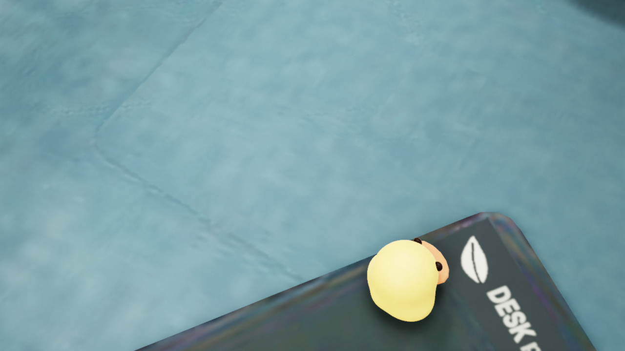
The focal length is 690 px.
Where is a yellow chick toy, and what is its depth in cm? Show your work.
Position in the image: (404, 284)
Edges: (387, 312), (423, 241)
Size in pixels = √((423 - 387)² + (312 - 241)²) = 80 px
Physical size ≈ 3.7 cm
Depth = focal length · physical size / size in pixels = 690 · 3.7 / 80 = 31.9 cm
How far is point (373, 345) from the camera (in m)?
0.317
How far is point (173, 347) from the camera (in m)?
0.325
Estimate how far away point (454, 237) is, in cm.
34.2
